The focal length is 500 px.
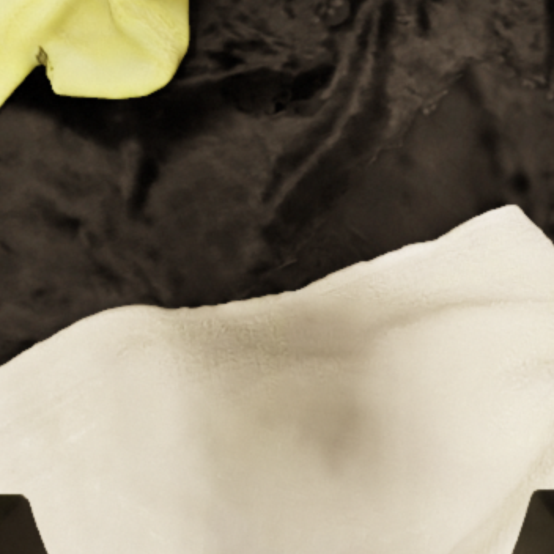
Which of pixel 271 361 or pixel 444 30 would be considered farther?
pixel 444 30

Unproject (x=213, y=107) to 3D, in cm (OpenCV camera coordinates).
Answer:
(-2.5, -7.0, 21.4)

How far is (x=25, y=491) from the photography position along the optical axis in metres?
0.220

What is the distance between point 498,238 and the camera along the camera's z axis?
207mm

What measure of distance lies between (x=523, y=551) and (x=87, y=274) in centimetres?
20.6

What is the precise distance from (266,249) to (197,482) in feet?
0.319

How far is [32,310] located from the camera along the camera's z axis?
0.227 m

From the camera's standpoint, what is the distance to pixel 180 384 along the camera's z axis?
19.9cm

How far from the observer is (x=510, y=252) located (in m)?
0.204

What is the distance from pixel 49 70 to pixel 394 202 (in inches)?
5.81

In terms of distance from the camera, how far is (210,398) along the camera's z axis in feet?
0.643

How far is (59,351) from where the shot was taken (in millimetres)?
216

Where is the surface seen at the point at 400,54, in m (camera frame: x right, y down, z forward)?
(0.055, -0.098, 0.217)

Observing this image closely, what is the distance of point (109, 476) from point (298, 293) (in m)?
0.108

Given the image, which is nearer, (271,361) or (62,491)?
(271,361)

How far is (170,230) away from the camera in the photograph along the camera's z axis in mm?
223

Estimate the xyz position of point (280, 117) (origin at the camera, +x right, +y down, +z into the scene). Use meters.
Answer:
(0.003, -0.070, 0.220)

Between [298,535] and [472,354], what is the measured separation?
97mm

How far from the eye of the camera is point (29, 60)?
20.8 centimetres

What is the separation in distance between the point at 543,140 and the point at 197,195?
0.509ft
